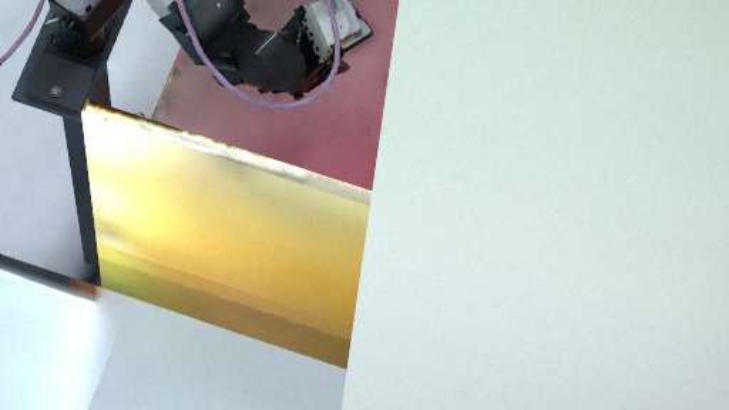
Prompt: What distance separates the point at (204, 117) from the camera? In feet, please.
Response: 10.3 feet

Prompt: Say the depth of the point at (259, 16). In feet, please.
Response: 10.5 feet

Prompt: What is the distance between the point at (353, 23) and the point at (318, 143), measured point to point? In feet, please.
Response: 1.1 feet

